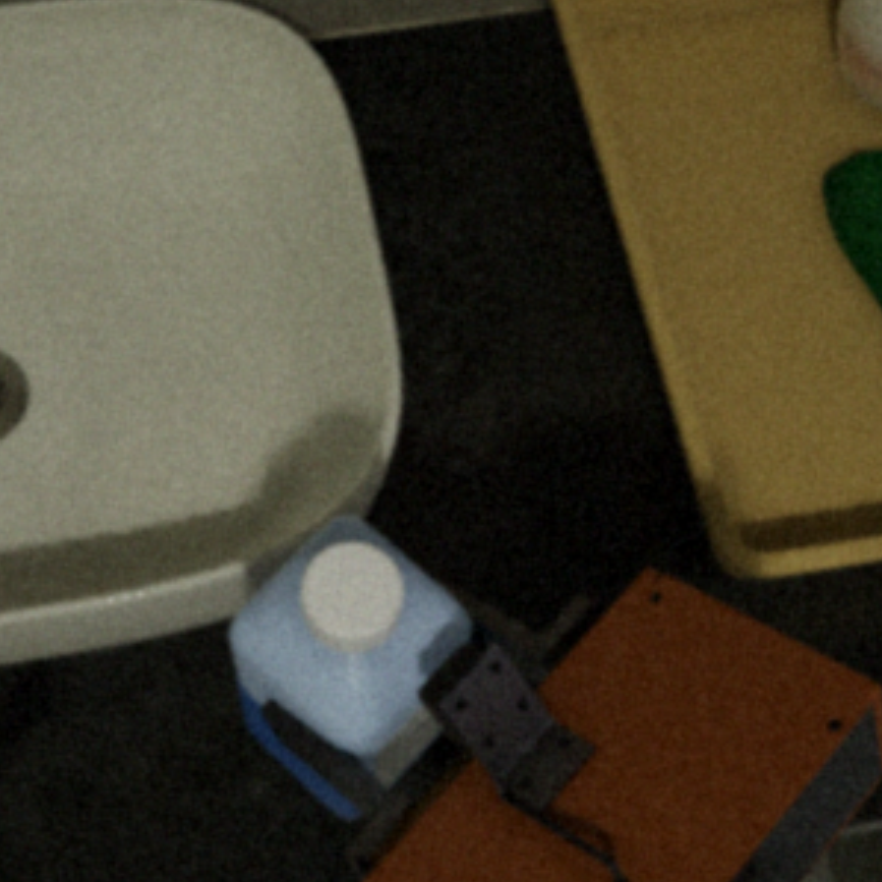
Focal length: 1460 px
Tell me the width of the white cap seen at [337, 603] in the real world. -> About 0.033 meters
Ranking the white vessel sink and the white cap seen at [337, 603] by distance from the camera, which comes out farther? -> The white vessel sink
